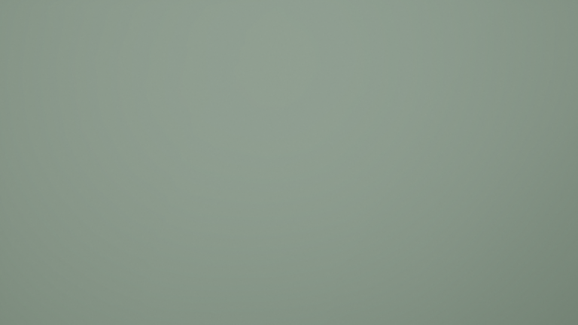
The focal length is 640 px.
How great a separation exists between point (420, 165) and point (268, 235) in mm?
72

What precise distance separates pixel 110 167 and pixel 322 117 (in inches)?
2.99

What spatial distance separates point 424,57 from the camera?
23.9cm

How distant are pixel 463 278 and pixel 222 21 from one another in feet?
0.628

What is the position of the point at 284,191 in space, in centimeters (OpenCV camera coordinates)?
(-0.2, 1.1, 23.2)

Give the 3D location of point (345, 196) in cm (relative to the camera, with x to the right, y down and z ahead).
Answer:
(2.2, 1.3, 24.9)

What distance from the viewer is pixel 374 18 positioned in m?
0.219

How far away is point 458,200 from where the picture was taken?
0.286 metres

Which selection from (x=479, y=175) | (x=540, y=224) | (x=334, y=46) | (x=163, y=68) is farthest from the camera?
(x=540, y=224)

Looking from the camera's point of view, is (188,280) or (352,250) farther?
(352,250)

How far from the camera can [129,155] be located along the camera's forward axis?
19.5 cm

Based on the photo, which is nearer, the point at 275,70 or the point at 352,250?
the point at 275,70

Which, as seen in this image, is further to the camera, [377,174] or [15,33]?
[377,174]

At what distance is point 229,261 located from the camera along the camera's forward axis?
0.233 m

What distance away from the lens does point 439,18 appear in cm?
23.4

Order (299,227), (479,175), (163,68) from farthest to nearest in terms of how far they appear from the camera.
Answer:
(479,175), (299,227), (163,68)

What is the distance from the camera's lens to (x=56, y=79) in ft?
0.573

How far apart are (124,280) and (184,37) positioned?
8.4 cm

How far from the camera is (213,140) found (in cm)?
20.8

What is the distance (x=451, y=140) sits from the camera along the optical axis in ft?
0.873

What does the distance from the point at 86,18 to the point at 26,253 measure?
0.074 meters

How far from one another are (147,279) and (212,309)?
3.3cm

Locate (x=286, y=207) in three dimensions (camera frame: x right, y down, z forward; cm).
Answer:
(-0.1, 1.7, 23.5)
